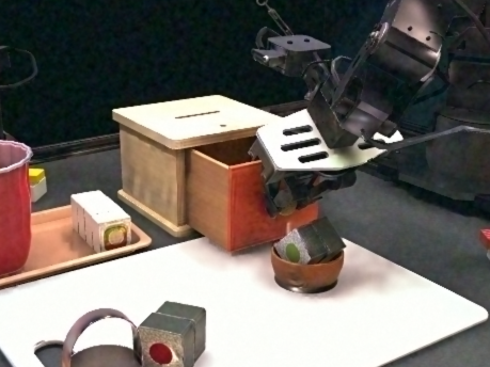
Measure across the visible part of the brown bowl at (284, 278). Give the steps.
True size ≈ 6.1 cm
Edge pixels: (272, 264), (339, 274)
Apparent size = √((339 - 272)² + (274 - 264)²) = 68 px
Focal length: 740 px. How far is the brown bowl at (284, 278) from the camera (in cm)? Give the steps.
Distance = focal length × true size / apparent size = 740 × 6.1 / 68 = 66.4 cm
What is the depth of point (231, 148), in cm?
84.6
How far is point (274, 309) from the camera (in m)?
0.636
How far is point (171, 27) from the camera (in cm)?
112.0
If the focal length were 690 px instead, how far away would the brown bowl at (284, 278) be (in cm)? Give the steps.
Distance = focal length × true size / apparent size = 690 × 6.1 / 68 = 61.9 cm
